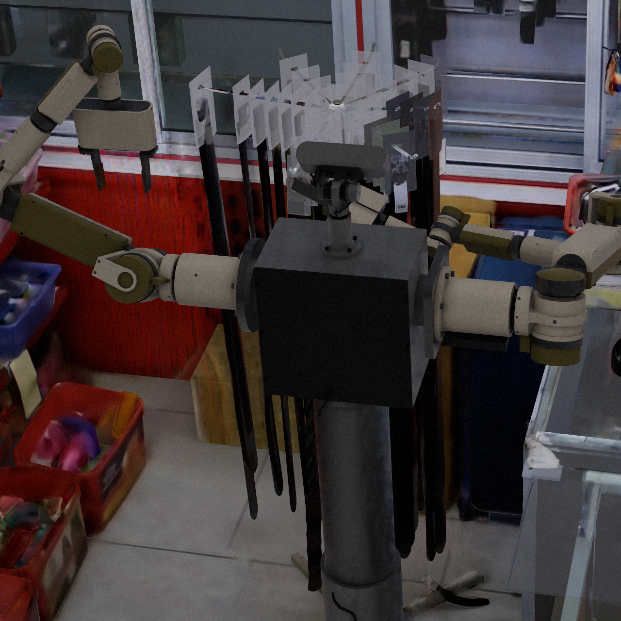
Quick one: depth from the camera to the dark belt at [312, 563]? The estimated depth of the dark belt at [312, 563] from the camera is 4.16 m.
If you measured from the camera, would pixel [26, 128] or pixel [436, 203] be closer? Comparing pixel [26, 128] with pixel [436, 203], the nearer to the camera is pixel [26, 128].
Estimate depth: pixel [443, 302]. In camera coordinates, pixel [443, 302] has a depth of 3.08 m.
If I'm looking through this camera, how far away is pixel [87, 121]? Seen from the camera, pixel [87, 121] lies at a depth of 3.34 m.
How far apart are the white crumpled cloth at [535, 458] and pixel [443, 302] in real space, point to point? The white crumpled cloth at [535, 458] and pixel [443, 302] sit about 0.80 m from each other.
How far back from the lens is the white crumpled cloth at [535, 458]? The camera is separated from the white crumpled cloth at [535, 458] by 3.77 m.
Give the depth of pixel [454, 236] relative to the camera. Measured from the camera, pixel [454, 236] is 3.56 m away.
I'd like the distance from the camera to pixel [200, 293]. Looking through the camera, pixel [200, 293] is about 3.19 m away.
